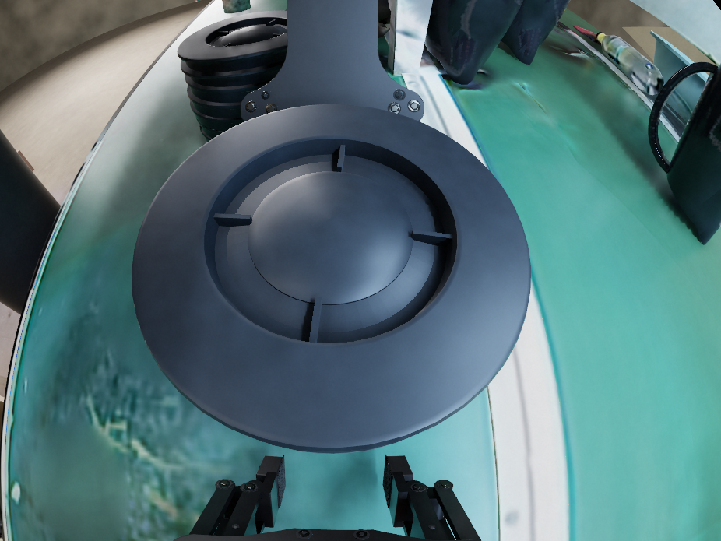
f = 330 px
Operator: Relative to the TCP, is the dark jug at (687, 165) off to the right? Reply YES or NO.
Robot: YES
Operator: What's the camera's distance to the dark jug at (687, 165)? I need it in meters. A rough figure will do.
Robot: 0.19 meters
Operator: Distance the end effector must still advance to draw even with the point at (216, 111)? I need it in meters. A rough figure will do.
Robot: 0.08 meters
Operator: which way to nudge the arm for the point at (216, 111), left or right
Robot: left
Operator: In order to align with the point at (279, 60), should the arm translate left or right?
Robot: left
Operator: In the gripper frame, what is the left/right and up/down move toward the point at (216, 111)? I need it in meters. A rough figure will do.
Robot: 0.09 meters to the left and 0.21 meters up
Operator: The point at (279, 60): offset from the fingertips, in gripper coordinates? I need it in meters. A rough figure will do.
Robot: 0.04 meters to the left, 0.23 meters up and 0.06 meters forward
